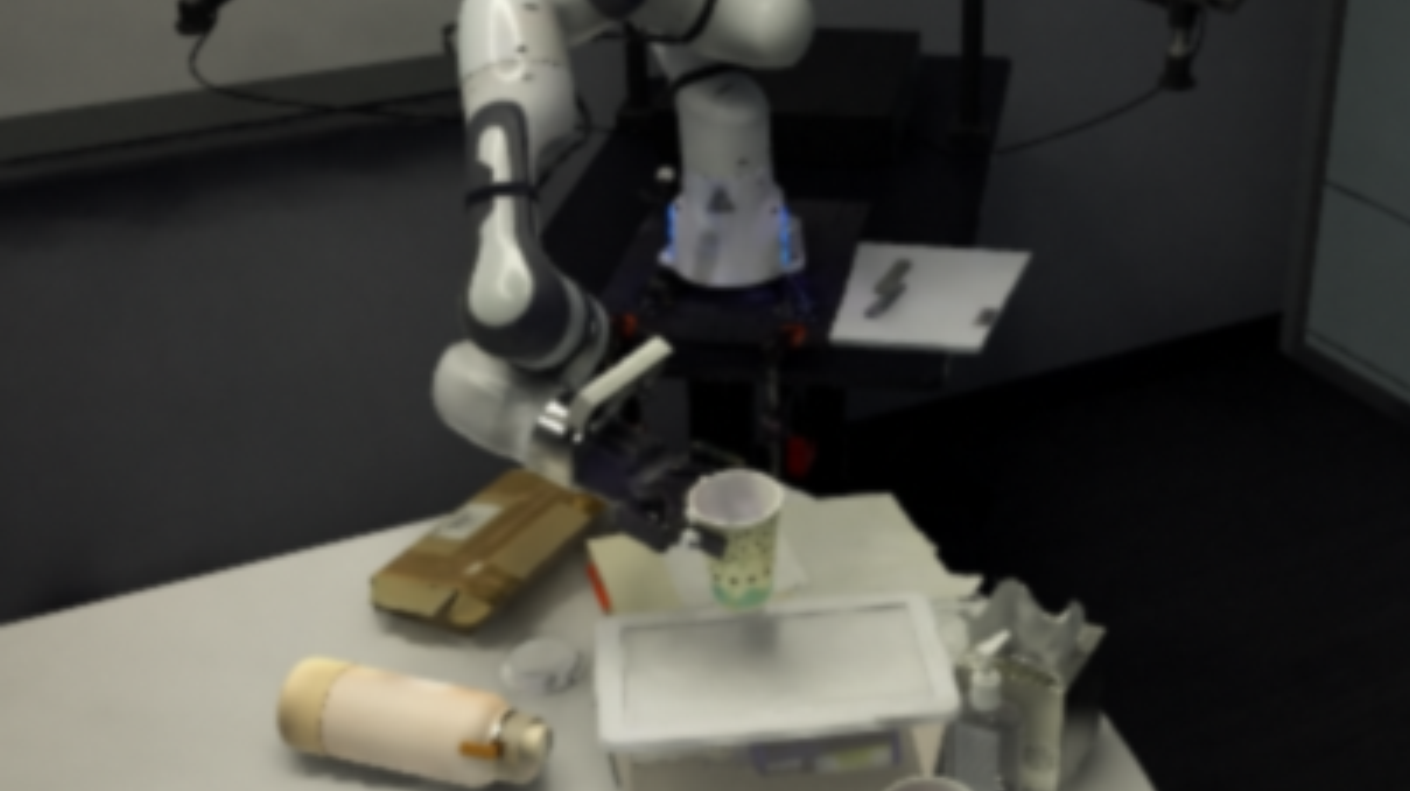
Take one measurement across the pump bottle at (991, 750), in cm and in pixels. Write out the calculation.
Real size ≈ 7.0 cm
Edge pixels: (948, 749), (1021, 752)
Size in the image = √((1021 − 948)² + (752 − 749)²) = 73 px
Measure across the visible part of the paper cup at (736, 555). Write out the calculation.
Real size ≈ 13.5 cm
Edge pixels: (736, 469), (736, 612)
Size in the image = 612 − 469 = 143 px
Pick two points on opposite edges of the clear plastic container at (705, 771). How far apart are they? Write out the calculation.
Real size ≈ 29.5 cm
Edge pixels: (622, 790), (937, 761)
Size in the image = √((937 − 622)² + (790 − 761)²) = 316 px
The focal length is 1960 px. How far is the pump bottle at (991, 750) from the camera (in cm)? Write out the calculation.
Depth = focal length × real size / size in the image = 1960 × 7.0 / 73 = 187.9 cm
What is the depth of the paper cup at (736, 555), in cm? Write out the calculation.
Depth = focal length × real size / size in the image = 1960 × 13.5 / 143 = 185.0 cm
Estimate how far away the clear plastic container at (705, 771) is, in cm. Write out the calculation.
Depth = focal length × real size / size in the image = 1960 × 29.5 / 316 = 183.0 cm
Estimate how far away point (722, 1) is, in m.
2.25
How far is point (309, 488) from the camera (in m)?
3.32
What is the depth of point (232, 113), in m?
2.95
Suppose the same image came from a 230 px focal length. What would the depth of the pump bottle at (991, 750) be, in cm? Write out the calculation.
Depth = focal length × real size / size in the image = 230 × 7.0 / 73 = 22.1 cm
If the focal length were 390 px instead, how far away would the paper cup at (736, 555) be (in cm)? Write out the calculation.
Depth = focal length × real size / size in the image = 390 × 13.5 / 143 = 36.8 cm
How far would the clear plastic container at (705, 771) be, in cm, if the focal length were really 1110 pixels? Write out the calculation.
Depth = focal length × real size / size in the image = 1110 × 29.5 / 316 = 103.6 cm
